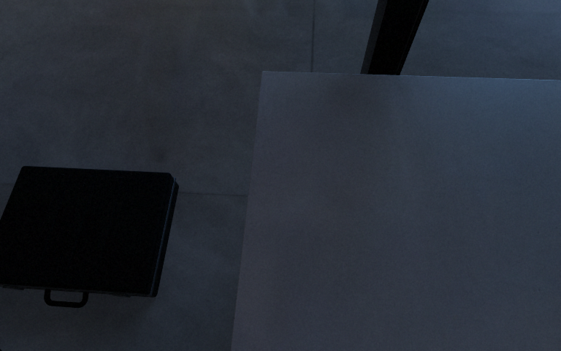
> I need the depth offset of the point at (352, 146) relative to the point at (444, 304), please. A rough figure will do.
The camera's distance to the point at (352, 146) is greater than its distance to the point at (444, 304) by 4 inches.
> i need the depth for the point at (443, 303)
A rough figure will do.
The z-distance from the camera to the point at (443, 303) is 16 inches.
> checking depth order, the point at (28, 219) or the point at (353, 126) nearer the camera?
Of the two, the point at (28, 219) and the point at (353, 126), the one nearest the camera is the point at (353, 126).
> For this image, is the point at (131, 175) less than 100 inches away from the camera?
Yes
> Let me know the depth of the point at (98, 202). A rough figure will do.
The camera depth at the point at (98, 202) is 46 inches.
